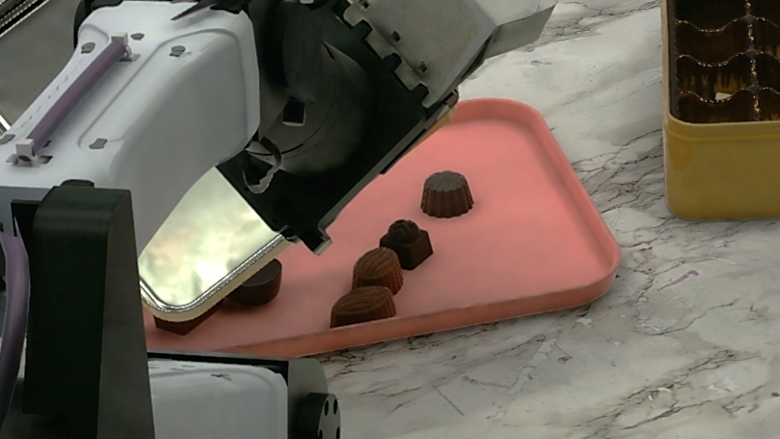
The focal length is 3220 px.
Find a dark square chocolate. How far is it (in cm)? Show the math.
Location: (418, 247)
Endpoints: (389, 225), (425, 260)
Size in the image = sqrt((425 - 389)^2 + (260 - 225)^2) = 50 px
True size: about 2.6 cm
Depth = focal length * true size / size in the image = 3220 * 2.6 / 50 = 167.4 cm
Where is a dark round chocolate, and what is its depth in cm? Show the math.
Location: (448, 198)
Endpoints: (422, 194), (471, 194)
Size in the image = 471 - 422 = 49 px
True size: about 2.7 cm
Depth = focal length * true size / size in the image = 3220 * 2.7 / 49 = 177.4 cm
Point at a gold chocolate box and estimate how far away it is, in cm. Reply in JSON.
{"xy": [768, 190], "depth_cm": 169.7}
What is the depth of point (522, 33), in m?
1.399
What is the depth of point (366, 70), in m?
1.404
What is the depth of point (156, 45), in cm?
117.6
